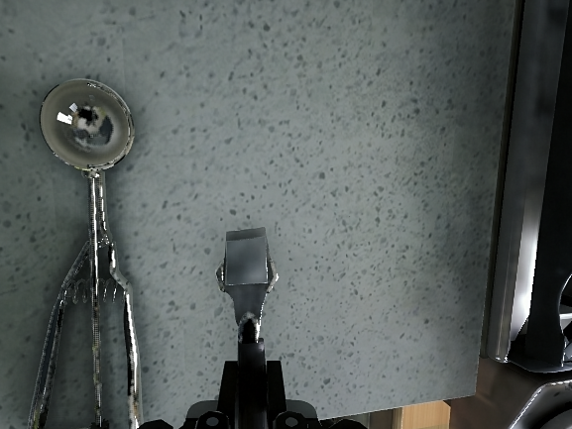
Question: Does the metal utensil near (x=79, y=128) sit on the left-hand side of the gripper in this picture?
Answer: Yes.

